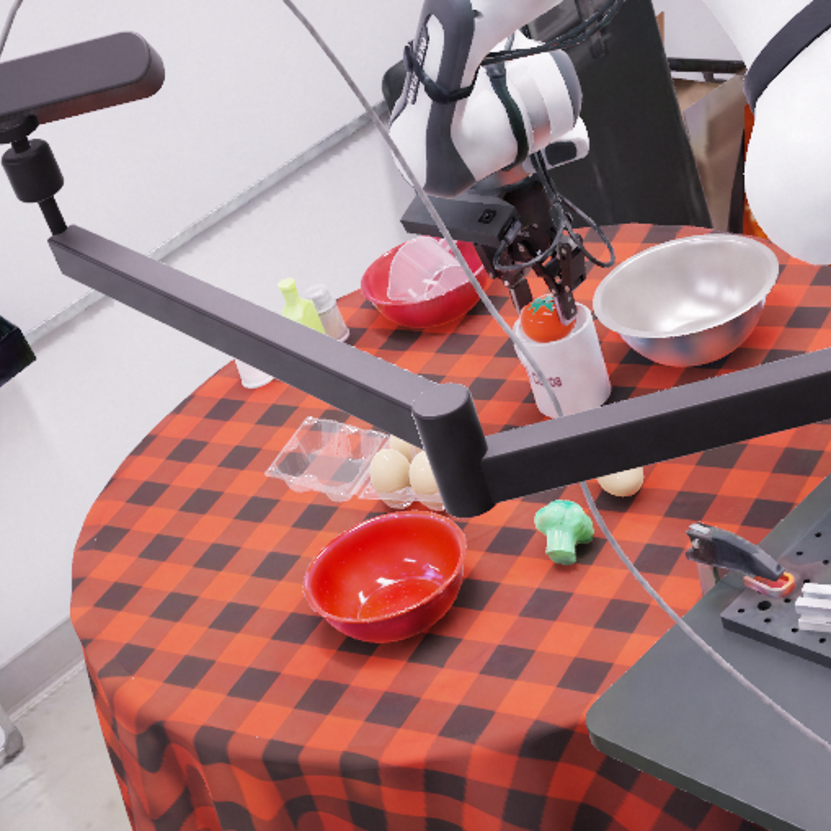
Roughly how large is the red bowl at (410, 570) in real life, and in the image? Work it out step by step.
Actual size ~ 16.0 cm
Edge pixels: (303, 577), (462, 577)
Size in pixels = 462 - 303 = 159 px
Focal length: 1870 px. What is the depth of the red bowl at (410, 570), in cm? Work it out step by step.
Distance from the camera = focal length * actual size / size in pixels = 1870 * 16.0 / 159 = 188.2 cm
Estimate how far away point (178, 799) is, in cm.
184.6
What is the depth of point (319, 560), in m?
1.827
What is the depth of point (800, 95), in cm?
115.7
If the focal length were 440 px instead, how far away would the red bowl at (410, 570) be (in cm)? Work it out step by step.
Distance from the camera = focal length * actual size / size in pixels = 440 * 16.0 / 159 = 44.3 cm
